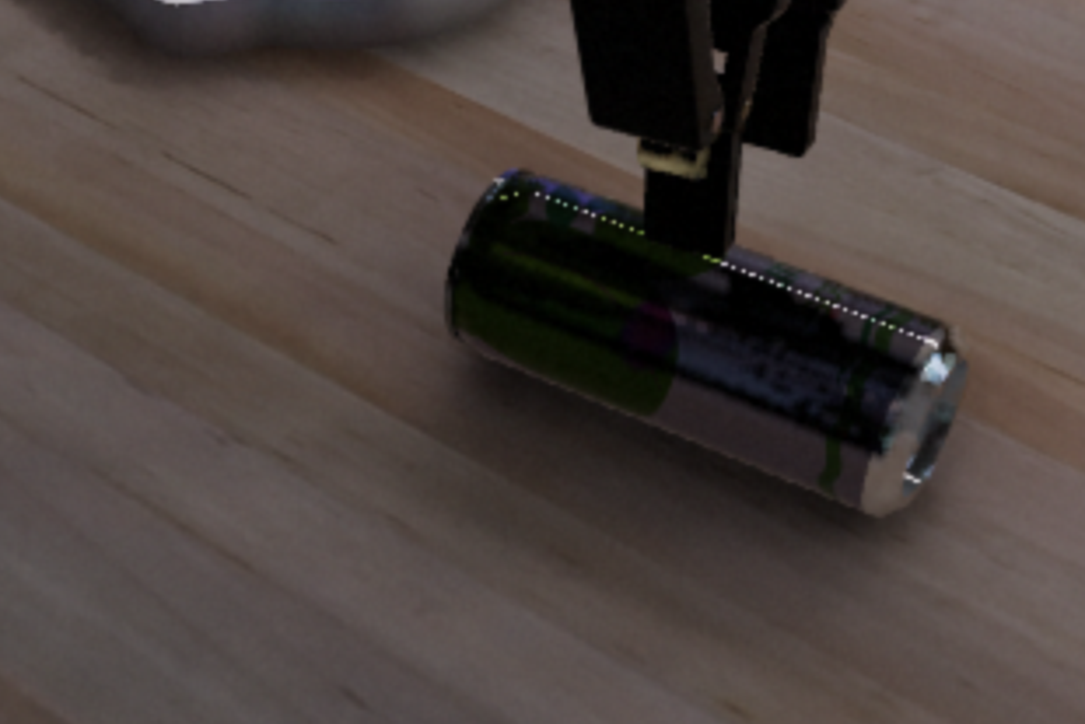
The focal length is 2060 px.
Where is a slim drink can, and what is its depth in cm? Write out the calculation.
Position in the image: (785, 334)
Opposite edges: (459, 238), (948, 433)
Apparent size = √((948 − 459)² + (433 − 238)²) = 526 px
Physical size ≈ 14.2 cm
Depth = focal length × physical size ÷ apparent size = 2060 × 14.2 ÷ 526 = 55.6 cm
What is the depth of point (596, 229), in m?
0.550
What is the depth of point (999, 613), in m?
0.530
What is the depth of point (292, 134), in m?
0.670
